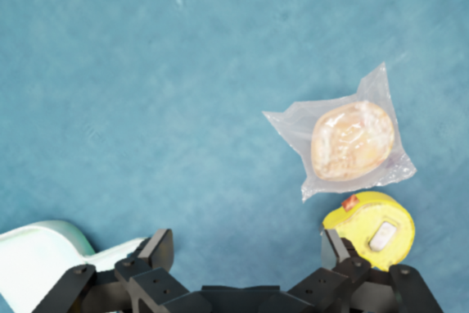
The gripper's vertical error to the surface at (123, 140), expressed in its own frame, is 3.8 centimetres up.
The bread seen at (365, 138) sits 15.0 centimetres from the gripper's fingertips.
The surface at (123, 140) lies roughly 19.9 centimetres from the fingertips.
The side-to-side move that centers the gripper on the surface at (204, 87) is 4.6 centimetres to the left.
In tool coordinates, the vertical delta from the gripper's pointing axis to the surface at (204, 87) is 8.9 centimetres up.
